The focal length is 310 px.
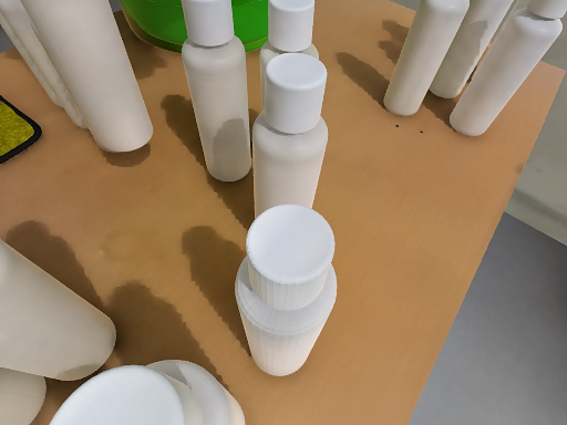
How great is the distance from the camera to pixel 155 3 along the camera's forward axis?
298 millimetres

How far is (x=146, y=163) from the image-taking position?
10.42 inches

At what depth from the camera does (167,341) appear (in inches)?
7.42

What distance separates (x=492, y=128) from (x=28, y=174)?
431mm

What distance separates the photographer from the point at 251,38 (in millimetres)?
345

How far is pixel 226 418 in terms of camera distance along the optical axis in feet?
0.277

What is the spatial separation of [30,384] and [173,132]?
0.208 meters

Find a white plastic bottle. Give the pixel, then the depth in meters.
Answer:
(85, 60), 0.158 meters

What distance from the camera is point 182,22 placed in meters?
0.312

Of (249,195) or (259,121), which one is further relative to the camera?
(249,195)

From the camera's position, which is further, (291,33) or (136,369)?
(291,33)

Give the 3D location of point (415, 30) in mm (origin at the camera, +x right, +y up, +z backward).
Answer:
(111, 153, -263)

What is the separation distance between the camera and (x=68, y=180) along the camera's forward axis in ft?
0.815

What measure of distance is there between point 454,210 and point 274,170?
18.5 cm

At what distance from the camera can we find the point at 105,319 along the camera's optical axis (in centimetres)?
17.7

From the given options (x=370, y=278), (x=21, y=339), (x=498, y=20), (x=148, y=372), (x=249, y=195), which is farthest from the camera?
(x=498, y=20)

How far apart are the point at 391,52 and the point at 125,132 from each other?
343 mm

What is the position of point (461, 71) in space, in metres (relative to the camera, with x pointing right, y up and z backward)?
(0.182, 0.144, -0.319)
